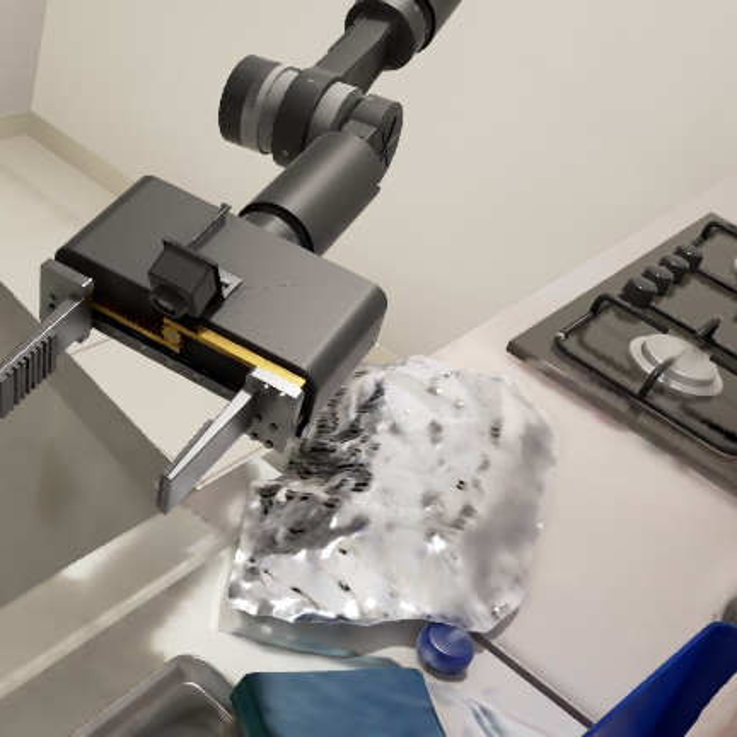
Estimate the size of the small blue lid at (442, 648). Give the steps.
Actual span ≈ 3.5 cm
Endpoints: (416, 642), (474, 656)
Span in the image = √((474 − 416)² + (656 − 642)²) = 60 px
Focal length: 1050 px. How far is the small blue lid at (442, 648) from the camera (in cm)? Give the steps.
Depth = focal length × actual span / span in the image = 1050 × 3.5 / 60 = 61.2 cm
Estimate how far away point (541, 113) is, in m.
2.121
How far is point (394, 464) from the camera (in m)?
0.723
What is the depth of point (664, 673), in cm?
53.4
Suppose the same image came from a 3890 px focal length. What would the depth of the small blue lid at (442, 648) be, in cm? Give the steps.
Depth = focal length × actual span / span in the image = 3890 × 3.5 / 60 = 226.9 cm
